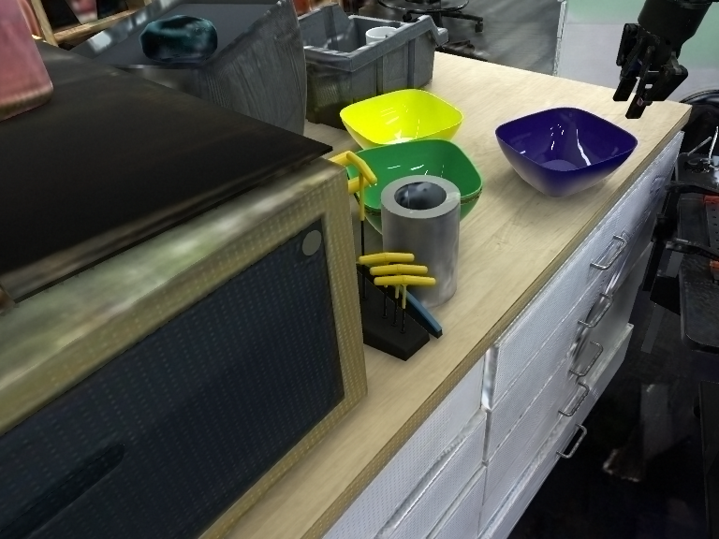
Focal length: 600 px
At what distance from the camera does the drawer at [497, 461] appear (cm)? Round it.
108 cm.
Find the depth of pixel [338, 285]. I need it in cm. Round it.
60 cm.
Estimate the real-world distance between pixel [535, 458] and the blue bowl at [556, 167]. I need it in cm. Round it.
66 cm.
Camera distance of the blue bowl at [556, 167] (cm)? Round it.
111 cm.
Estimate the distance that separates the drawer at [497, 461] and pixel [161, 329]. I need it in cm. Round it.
81 cm.
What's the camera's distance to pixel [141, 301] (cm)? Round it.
42 cm.
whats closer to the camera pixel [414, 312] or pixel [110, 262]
Pixel [110, 262].
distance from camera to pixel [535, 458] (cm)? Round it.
135 cm.
